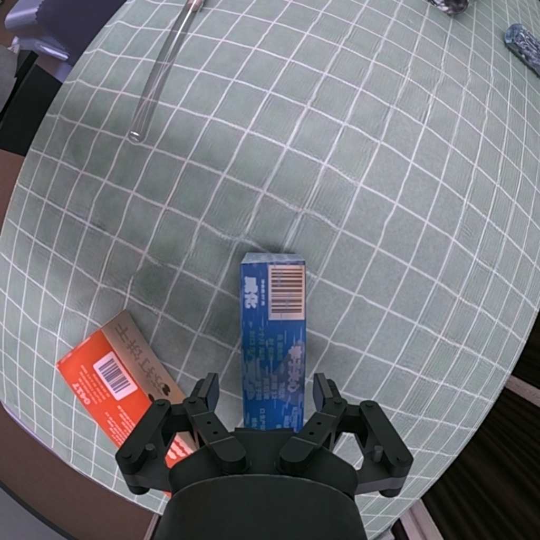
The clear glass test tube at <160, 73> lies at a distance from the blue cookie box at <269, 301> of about 0.236 m.
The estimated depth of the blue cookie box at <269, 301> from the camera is 0.183 m.
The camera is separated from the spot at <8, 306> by 0.239 m.
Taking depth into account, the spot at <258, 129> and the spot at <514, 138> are 0.329 m apart.
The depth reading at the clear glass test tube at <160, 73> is 0.198 m.
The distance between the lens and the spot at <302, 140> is 0.223 m.
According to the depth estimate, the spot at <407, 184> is 0.226 m from the camera.
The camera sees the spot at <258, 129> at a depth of 0.222 m.
